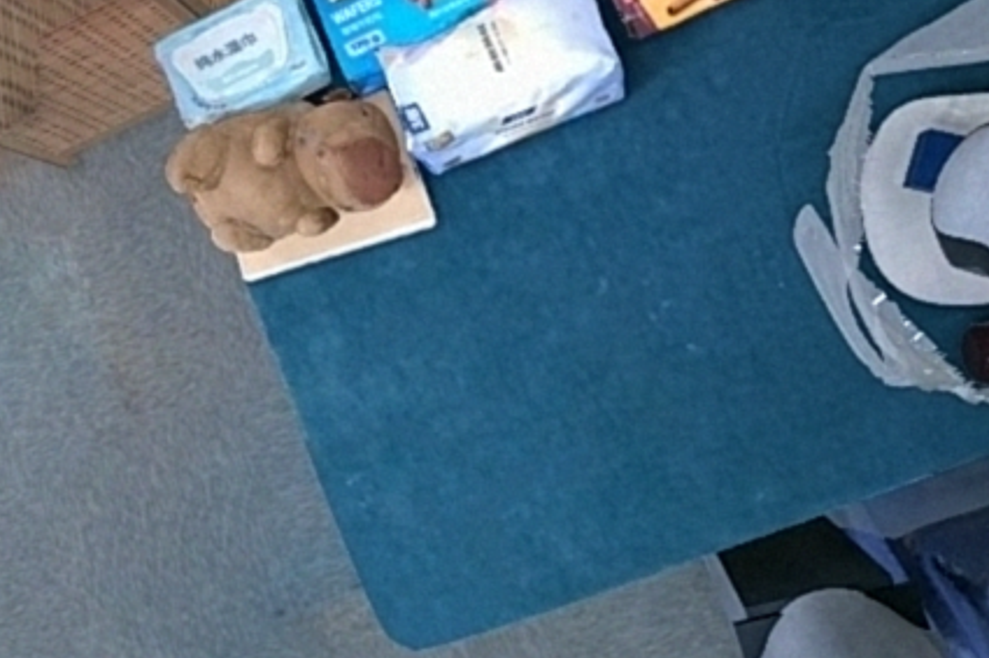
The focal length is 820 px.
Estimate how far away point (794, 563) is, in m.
0.882
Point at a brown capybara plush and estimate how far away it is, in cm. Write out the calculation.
Position in the image: (308, 156)
Edge pixels: (190, 198), (397, 141)
Span in the image = √((397 − 190)² + (198 − 141)²) = 215 px
Physical span ≈ 20.9 cm
Depth = focal length × physical span ÷ span in the image = 820 × 20.9 ÷ 215 = 79.7 cm
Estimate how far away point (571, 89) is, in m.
0.785
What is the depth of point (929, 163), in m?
0.723
